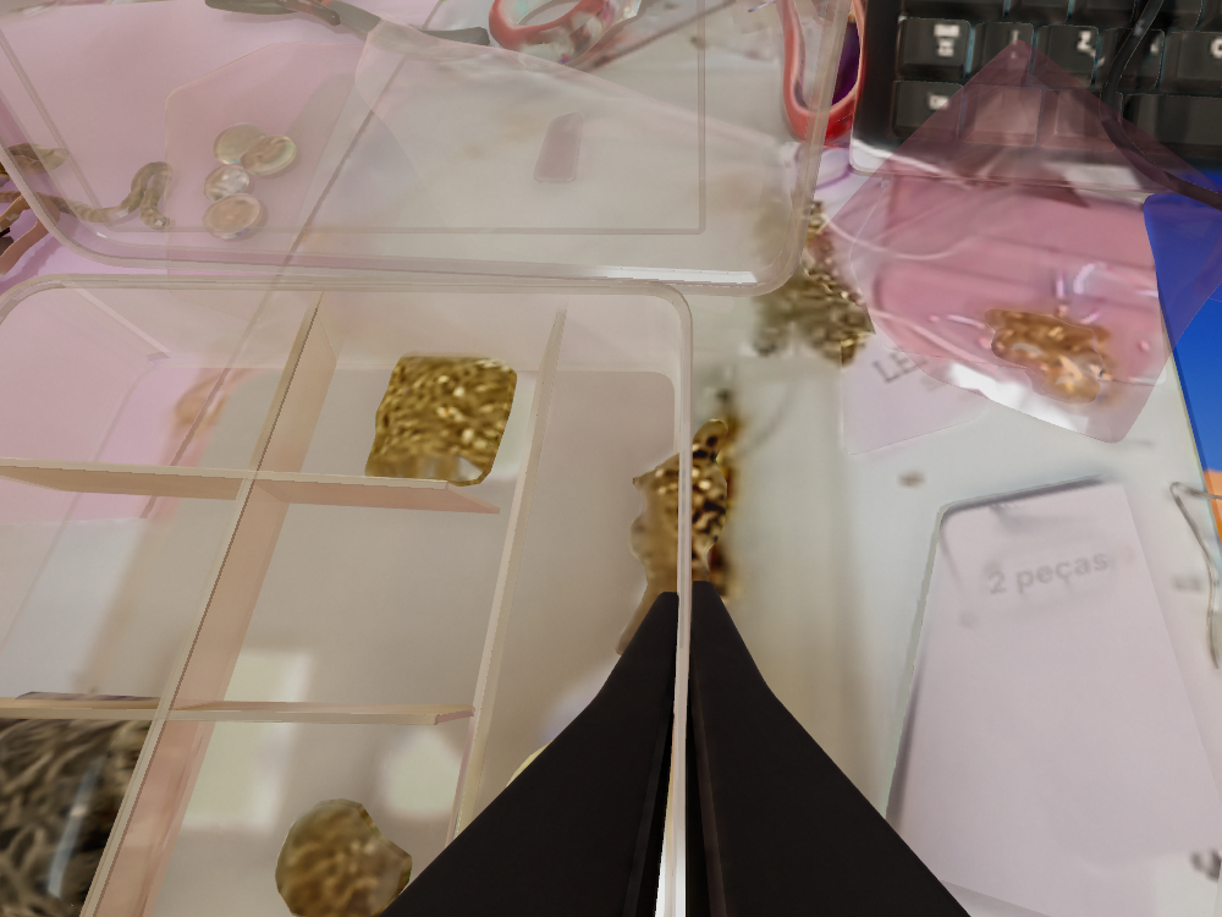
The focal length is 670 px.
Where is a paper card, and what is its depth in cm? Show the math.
Position in the image: (1003, 764)
Endpoints: (1040, 913), (1121, 485)
Apparent size = √((1121 - 1040)² + (913 - 485)²) = 436 px
Real size ≈ 9.3 cm
Distance from the camera = focal length · real size / apparent size = 670 · 9.3 / 436 = 14.3 cm
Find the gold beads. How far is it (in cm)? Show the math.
Position in the image: (449, 426)
Endpoints: (376, 411), (505, 425)
Apparent size = √((505 - 376)² + (425 - 411)²) = 130 px
Real size ≈ 2.9 cm
Distance from the camera = focal length · real size / apparent size = 670 · 2.9 / 130 = 14.9 cm
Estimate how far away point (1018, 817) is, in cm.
13.4
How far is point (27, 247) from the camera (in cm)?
20.3
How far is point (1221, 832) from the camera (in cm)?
13.4
